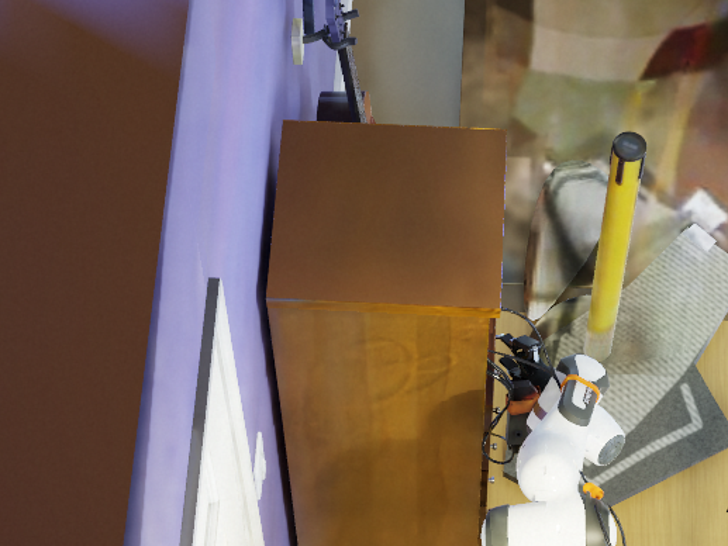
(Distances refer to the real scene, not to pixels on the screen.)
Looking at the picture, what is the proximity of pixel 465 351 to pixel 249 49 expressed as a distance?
714 mm

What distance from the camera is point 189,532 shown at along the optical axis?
2.916 metres

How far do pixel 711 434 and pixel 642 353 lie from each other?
25.3cm

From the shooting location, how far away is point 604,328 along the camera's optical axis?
16.876 ft

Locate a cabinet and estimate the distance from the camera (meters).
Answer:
(414, 293), 3.779 meters

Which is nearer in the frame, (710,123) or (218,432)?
(218,432)

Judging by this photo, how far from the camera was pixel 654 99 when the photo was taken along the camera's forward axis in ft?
18.817

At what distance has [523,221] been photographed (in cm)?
556.1

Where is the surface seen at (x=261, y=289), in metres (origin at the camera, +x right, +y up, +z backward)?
(-0.183, -0.029, -3.906)

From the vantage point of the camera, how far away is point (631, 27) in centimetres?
585.0

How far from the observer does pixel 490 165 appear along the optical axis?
153.67 inches

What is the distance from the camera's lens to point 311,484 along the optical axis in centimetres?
445.7

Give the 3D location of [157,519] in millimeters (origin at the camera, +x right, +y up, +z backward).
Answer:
(-253, -302, -2684)

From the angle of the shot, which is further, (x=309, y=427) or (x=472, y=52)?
(x=472, y=52)

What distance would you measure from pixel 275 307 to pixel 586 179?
1.957 meters

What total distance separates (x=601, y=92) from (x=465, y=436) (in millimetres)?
1782

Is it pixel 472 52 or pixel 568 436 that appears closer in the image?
pixel 568 436

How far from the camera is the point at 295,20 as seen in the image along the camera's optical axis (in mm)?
4174

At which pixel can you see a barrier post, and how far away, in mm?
(627,172), 4505 mm
